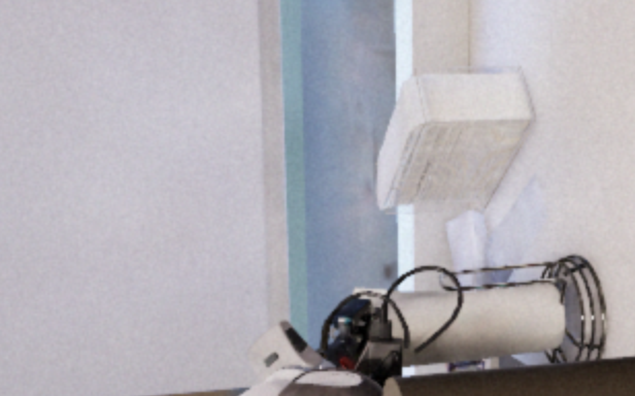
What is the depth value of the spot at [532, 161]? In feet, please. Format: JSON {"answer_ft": 5.3}
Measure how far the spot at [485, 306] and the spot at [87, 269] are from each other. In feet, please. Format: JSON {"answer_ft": 2.4}
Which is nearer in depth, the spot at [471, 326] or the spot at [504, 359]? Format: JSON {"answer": "spot at [471, 326]"}
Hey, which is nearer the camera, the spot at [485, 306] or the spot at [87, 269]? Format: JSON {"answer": "spot at [485, 306]"}
